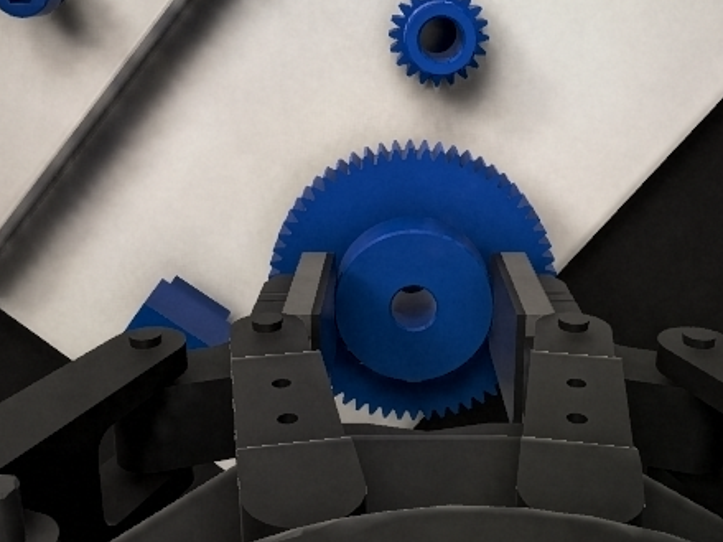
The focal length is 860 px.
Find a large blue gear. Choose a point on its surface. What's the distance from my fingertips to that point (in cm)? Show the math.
Where the fingertips would meet: pixel (413, 306), depth: about 17.8 cm
Large blue gear: pixel (425, 356), depth: about 18.0 cm
Forward = object depth - fingertip depth = 18.0 - 17.8 = 0.2 cm
Right of the fingertips: about 0.3 cm
Down from the fingertips: about 1.1 cm
Total distance = sqrt(forward^2 + right^2 + down^2) = sqrt(0.2^2 + 0.3^2 + 1.1^2) = 1.2 cm
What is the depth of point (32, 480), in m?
0.104
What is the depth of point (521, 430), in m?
0.111
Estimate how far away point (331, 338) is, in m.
0.172
